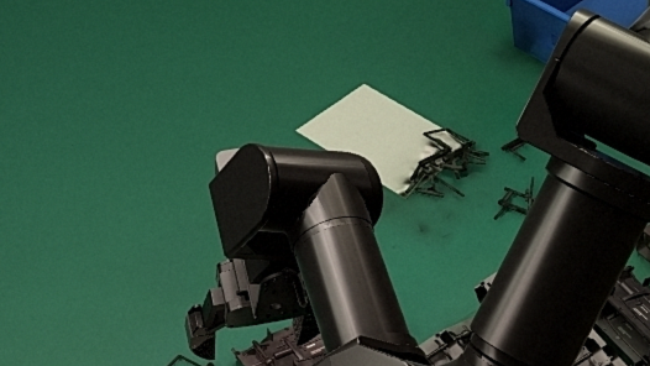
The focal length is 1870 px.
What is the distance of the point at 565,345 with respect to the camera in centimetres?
143.9

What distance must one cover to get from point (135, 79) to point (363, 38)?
323 millimetres

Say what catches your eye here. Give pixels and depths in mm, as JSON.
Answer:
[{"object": "toy car chassis", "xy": [633, 298], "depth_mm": 2141}, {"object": "white card", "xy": [398, 148], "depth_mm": 2408}]

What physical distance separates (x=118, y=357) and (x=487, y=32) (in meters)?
0.77

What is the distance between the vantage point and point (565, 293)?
4.680 ft

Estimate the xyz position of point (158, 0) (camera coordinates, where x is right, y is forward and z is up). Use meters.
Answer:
(-0.236, 2.649, 0.259)

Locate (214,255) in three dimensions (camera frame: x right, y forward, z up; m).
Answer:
(-0.134, 2.259, -0.088)

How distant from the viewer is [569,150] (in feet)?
4.67

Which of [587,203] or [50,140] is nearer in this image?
[587,203]

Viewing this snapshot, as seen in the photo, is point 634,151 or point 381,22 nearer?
point 634,151

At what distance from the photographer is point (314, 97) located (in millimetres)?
2489

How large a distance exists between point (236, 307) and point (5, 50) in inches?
35.32

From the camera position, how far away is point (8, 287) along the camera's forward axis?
87.06 inches

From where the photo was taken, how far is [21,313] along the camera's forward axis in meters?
2.18

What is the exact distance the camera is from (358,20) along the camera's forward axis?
103.06 inches

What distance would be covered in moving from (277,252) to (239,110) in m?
0.81

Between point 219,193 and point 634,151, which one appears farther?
point 219,193

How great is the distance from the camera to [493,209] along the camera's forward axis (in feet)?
7.64
